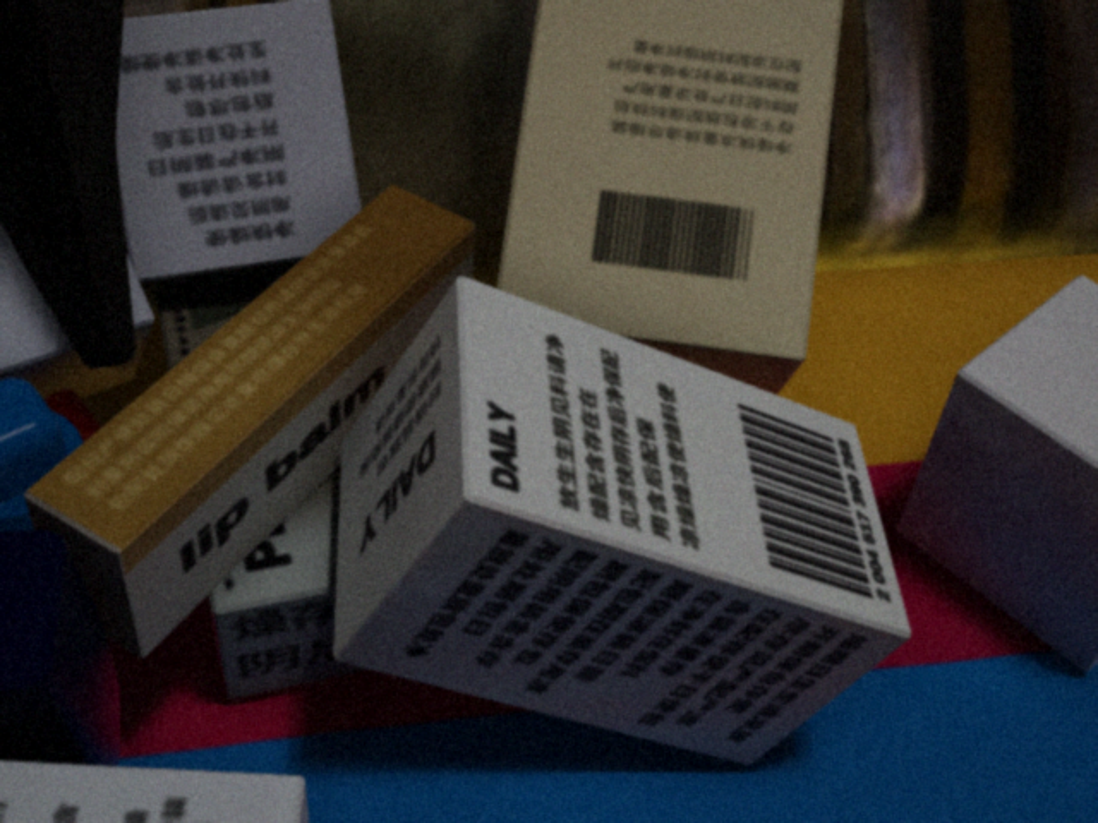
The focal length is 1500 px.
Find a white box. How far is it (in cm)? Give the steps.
Pixel: (721, 554)
Edges: (341, 454), (900, 595)
Apparent span = √((900 − 341)² + (595 − 454)²) = 577 px
Real span ≈ 8.2 cm
Depth = focal length × real span ÷ apparent span = 1500 × 8.2 ÷ 577 = 21.3 cm
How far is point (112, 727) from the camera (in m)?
0.206
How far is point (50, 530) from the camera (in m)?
0.197
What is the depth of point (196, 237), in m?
0.248
